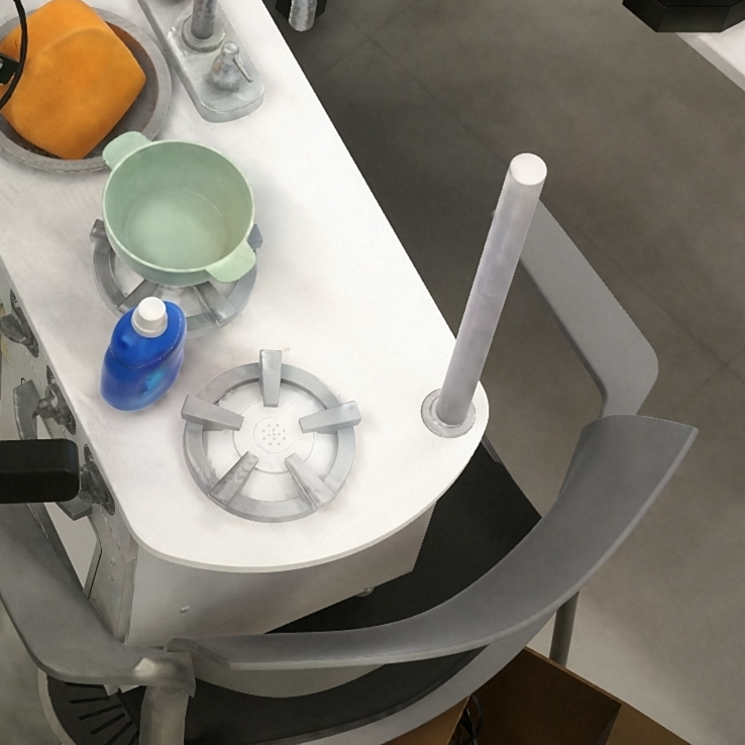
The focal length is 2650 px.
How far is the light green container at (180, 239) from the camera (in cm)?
204.8
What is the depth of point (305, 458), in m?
2.02
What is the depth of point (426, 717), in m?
2.43
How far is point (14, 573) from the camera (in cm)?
222.2
